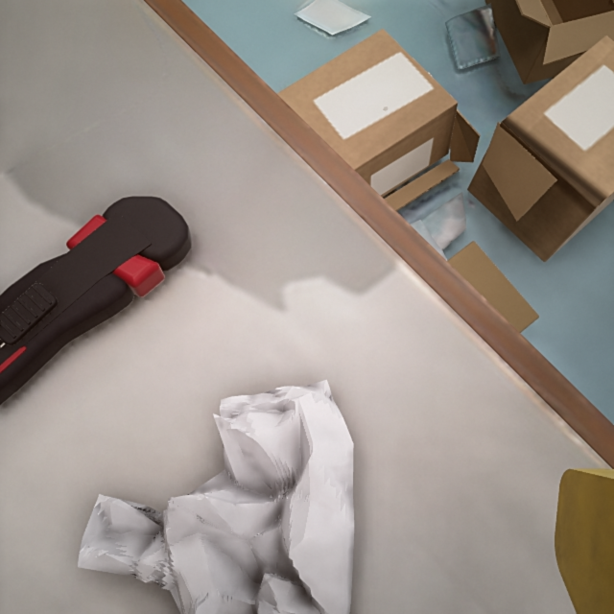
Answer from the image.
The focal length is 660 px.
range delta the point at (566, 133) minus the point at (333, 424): 68.1 centimetres
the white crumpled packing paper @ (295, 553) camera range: 23.6 centimetres
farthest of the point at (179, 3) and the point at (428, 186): the point at (428, 186)
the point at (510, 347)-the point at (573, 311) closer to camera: the point at (510, 347)
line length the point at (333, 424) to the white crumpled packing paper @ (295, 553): 5.0 centimetres
